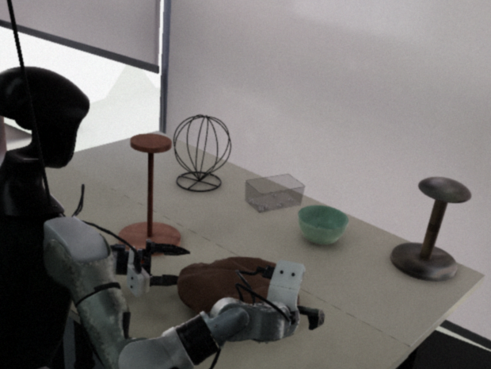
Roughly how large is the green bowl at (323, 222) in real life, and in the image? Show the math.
Physical size: about 12.2 cm
Edge pixels: (298, 224), (347, 224)
Size in pixels = 347 - 298 = 49 px
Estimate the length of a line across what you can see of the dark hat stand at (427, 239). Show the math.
Physical size: about 24.8 cm
Edge pixels: (420, 279), (440, 177)
Size in pixels = sqrt((440 - 420)^2 + (279 - 177)^2) = 104 px
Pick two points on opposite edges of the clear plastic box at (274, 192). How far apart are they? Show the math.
Physical size: about 16.9 cm
Edge pixels: (244, 197), (304, 188)
Size in pixels = sqrt((304 - 244)^2 + (197 - 188)^2) = 61 px
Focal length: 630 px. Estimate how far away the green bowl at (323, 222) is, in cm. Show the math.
Distance from the camera = focal length * physical size / size in pixels = 630 * 12.2 / 49 = 156.9 cm
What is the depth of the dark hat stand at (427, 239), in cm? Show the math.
Distance from the camera = focal length * physical size / size in pixels = 630 * 24.8 / 104 = 150.2 cm
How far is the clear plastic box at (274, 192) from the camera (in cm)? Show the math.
Distance from the camera = focal length * physical size / size in pixels = 630 * 16.9 / 61 = 174.5 cm
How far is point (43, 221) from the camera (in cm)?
94.2
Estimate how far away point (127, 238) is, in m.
1.483
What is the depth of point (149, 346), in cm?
86.6
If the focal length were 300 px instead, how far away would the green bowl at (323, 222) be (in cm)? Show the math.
Distance from the camera = focal length * physical size / size in pixels = 300 * 12.2 / 49 = 74.7 cm
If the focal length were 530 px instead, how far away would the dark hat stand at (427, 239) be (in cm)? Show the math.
Distance from the camera = focal length * physical size / size in pixels = 530 * 24.8 / 104 = 126.4 cm
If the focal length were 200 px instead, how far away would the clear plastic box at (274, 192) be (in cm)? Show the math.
Distance from the camera = focal length * physical size / size in pixels = 200 * 16.9 / 61 = 55.4 cm
